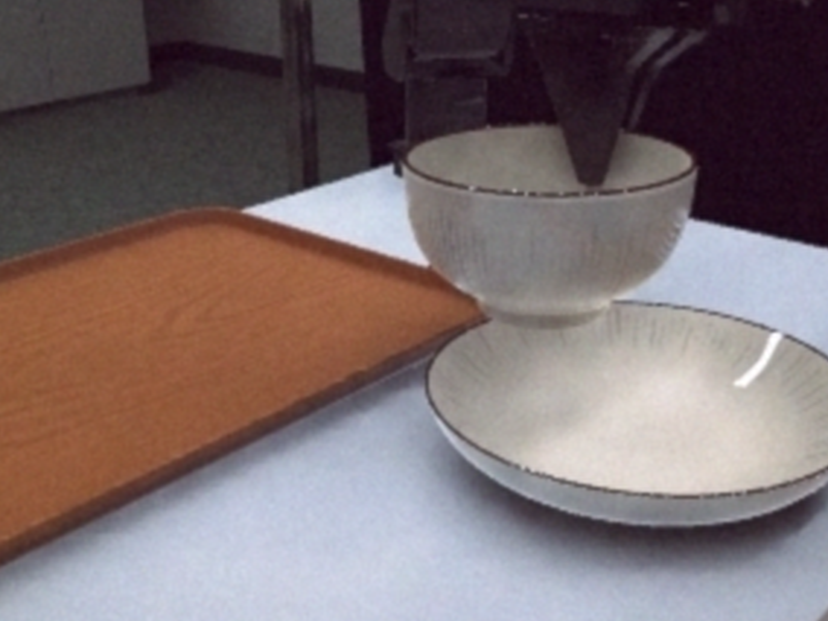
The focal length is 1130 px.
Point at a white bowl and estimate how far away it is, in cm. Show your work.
Position in the image: (552, 246)
Edge pixels: (411, 225), (685, 225)
Span in pixels = 685 - 411 = 274 px
True span ≈ 10.4 cm
Depth = focal length × true span / span in pixels = 1130 × 10.4 / 274 = 42.9 cm
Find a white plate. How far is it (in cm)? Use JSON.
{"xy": [747, 438], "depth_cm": 47.5}
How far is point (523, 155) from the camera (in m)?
0.510
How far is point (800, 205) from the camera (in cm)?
162.6
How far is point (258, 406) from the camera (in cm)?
51.6
